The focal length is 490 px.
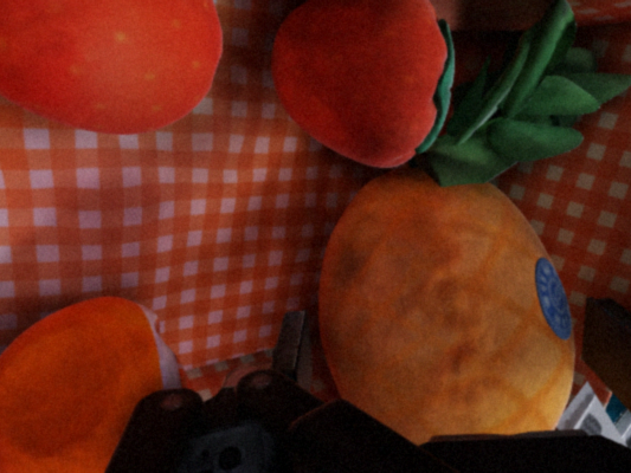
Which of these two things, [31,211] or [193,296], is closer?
[31,211]

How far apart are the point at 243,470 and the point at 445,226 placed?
0.266ft

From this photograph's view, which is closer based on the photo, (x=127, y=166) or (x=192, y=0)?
(x=192, y=0)

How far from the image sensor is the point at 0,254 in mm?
132

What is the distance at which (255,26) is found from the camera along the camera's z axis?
0.145 meters

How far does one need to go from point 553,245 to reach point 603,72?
0.202 feet

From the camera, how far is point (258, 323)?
192 millimetres

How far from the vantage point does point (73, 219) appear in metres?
0.138

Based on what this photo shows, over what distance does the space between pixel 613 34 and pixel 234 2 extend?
0.390ft

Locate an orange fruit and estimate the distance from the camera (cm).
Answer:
(439, 267), 13.4 cm

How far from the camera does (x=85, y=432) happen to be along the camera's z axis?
11.1cm

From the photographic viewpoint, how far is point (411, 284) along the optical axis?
0.135 metres

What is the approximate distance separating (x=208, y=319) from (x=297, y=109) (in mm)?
83

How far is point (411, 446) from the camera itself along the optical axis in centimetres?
8.1

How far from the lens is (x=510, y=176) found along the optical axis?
18.5 cm

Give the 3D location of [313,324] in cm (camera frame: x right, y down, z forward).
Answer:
(-0.1, 3.7, 20.9)

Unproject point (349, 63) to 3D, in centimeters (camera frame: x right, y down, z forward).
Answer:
(0.8, -4.3, 12.1)

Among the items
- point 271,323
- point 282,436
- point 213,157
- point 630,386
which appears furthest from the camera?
point 271,323

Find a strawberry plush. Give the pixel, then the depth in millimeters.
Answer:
[347,96], 124 millimeters
